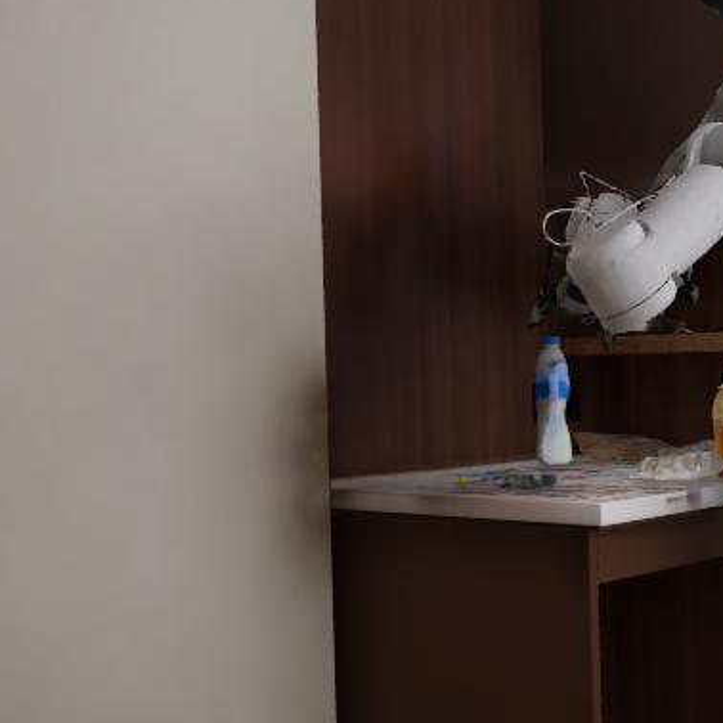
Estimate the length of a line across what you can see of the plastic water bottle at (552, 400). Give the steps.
Real size ≈ 21.8 cm
Opposite edges: (551, 344), (554, 464)
Size in pixels = √((554 − 551)² + (464 − 344)²) = 120 px
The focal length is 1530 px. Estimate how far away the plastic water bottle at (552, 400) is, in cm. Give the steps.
Depth = focal length × real size ÷ size in pixels = 1530 × 21.8 ÷ 120 = 277.9 cm
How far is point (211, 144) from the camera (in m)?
2.180
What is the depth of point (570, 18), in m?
2.929
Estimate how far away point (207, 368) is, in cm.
216.8
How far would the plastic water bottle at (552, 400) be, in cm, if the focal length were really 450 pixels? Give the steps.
Depth = focal length × real size ÷ size in pixels = 450 × 21.8 ÷ 120 = 81.8 cm
